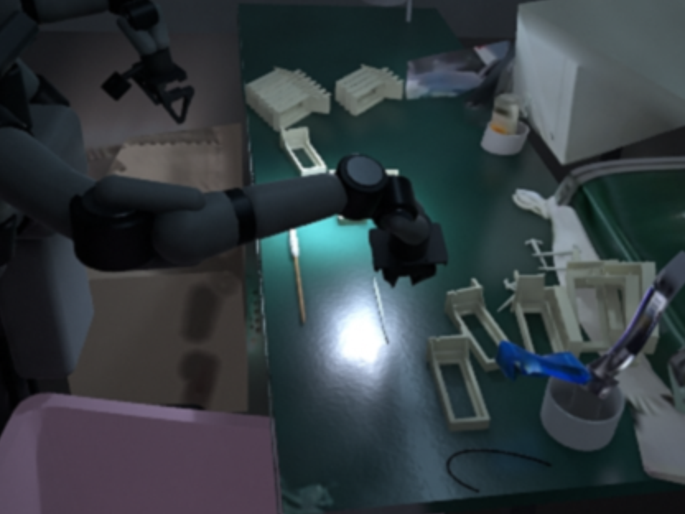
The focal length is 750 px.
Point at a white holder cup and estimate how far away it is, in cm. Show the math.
Pixel: (494, 140)
Opposite edges: (482, 137), (526, 137)
Apparent size = 526 - 482 = 44 px
Actual size ≈ 9.1 cm
Depth = focal length × actual size / apparent size = 750 × 9.1 / 44 = 155.1 cm
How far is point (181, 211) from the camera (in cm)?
77.0
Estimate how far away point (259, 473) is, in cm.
120.5
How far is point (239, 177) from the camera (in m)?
2.03
